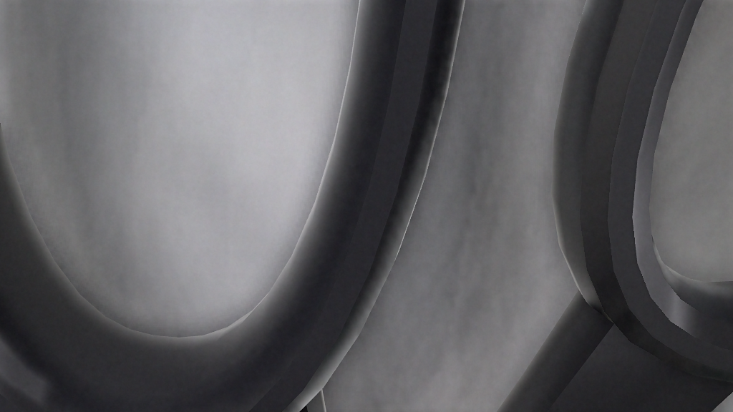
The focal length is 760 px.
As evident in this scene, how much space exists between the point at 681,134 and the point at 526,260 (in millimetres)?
18

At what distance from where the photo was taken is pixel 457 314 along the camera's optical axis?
0.235 ft

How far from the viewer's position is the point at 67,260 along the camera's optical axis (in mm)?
69

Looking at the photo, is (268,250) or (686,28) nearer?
(686,28)

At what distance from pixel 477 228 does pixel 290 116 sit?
19mm

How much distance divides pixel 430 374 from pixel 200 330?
2.2 cm

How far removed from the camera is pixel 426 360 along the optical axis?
0.073 m

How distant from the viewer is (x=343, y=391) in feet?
0.241

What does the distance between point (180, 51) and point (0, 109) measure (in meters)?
0.017

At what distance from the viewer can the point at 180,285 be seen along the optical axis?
70 mm

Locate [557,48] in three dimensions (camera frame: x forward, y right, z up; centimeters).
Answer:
(6.4, 1.6, 1.3)

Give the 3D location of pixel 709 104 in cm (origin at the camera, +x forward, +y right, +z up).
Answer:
(7.0, 3.1, 0.9)

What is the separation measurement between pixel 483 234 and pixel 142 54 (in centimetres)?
3.3

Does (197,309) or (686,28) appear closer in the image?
(686,28)

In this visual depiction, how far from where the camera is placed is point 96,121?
6.4cm

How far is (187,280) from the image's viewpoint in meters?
0.069

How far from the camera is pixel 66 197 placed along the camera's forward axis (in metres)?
0.067

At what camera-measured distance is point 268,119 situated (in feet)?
0.209

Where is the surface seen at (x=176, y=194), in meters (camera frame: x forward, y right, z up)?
(0.066, -0.017, 0.001)
